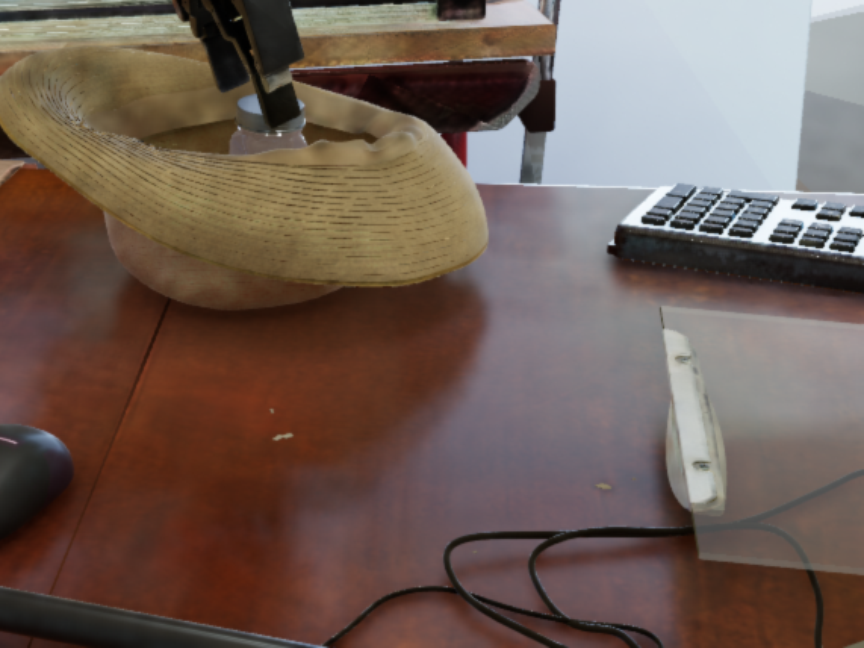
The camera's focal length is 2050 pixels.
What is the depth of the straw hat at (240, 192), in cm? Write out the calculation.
Actual size ≈ 28.7 cm
Edges: (18, 145), (486, 244)
Size in the image = sqrt((486 - 18)^2 + (244 - 145)^2) = 478 px
Depth = focal length * actual size / size in the image = 2050 * 28.7 / 478 = 123.1 cm
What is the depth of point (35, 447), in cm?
101.0
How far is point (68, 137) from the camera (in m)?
1.174
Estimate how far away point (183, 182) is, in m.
1.158
